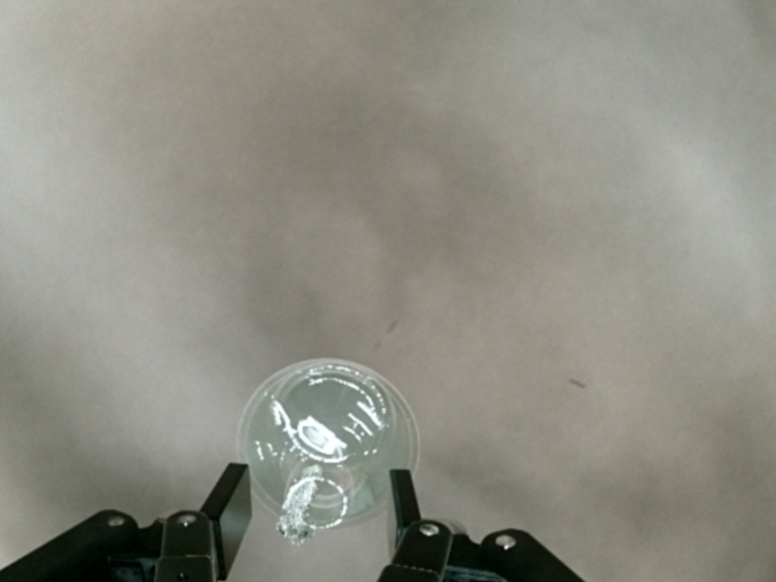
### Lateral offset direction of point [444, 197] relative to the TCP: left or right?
right

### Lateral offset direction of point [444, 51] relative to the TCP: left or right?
right

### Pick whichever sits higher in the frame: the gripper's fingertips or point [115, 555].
the gripper's fingertips

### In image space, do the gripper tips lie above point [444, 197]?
no

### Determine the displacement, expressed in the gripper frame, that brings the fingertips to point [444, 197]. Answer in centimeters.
5.5 right; 10.9 up; 8.7 forward

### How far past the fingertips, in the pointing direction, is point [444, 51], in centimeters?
8.7

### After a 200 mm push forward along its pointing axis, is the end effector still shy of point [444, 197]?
no

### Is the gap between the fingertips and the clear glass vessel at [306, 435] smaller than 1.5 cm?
no

